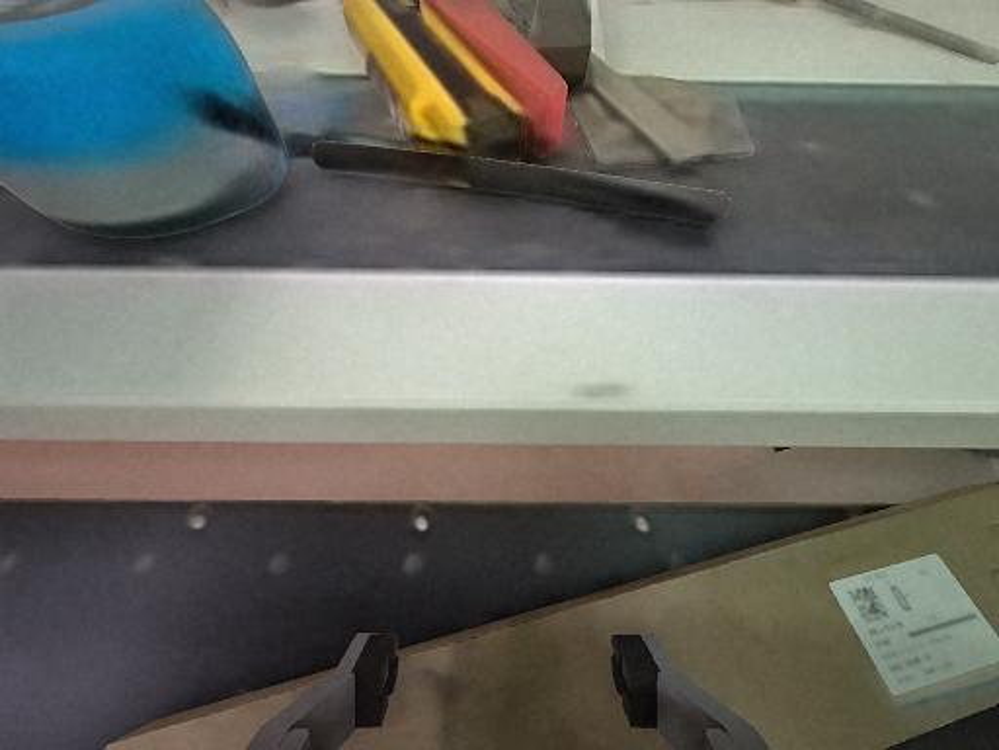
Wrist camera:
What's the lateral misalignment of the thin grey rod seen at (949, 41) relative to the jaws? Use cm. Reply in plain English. I need to move sideways to line up with the thin grey rod seen at (949, 41), and the move is 22.8 centimetres right.
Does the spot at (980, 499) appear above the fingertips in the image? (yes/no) Yes.
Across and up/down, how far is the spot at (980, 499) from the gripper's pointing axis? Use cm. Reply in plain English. The alignment correction needed for the spot at (980, 499) in the end effector's frame is 25.3 centimetres right and 3.5 centimetres up.
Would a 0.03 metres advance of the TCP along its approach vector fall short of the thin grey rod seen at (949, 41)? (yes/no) Yes.
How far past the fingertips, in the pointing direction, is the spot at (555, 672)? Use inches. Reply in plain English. The spot at (555, 672) lies ahead of the gripper tips, along the gripper axis, by 0.6 inches.
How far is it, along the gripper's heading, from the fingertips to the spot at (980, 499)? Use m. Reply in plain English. The forward distance from the fingertips along the approach axis to the spot at (980, 499) is 0.052 metres.
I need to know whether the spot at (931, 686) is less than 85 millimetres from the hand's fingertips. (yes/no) No.
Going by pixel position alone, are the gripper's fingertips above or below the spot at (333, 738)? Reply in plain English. The gripper's fingertips appear above the spot at (333, 738) in the camera image.
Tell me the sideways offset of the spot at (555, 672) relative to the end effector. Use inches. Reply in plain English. The left-right offset of the spot at (555, 672) with respect to the end effector is 0.8 inches right.
